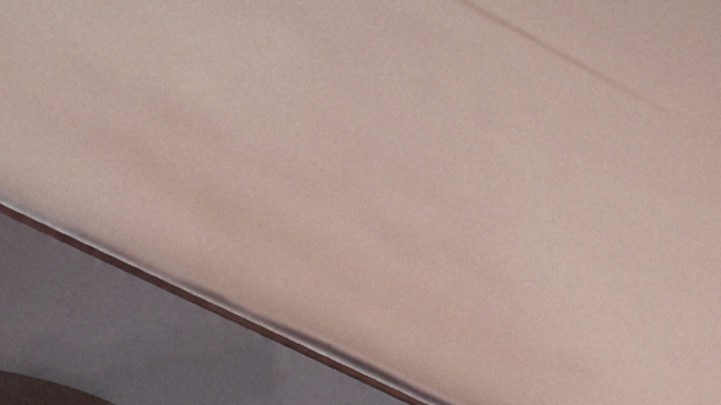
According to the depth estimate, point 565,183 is 41 inches from the camera.
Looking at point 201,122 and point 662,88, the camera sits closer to point 201,122.
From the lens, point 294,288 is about 36 inches away.
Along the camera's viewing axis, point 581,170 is 41 inches out.
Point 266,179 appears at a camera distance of 37 inches.
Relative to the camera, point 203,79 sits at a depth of 37 inches.
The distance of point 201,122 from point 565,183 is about 7 inches.
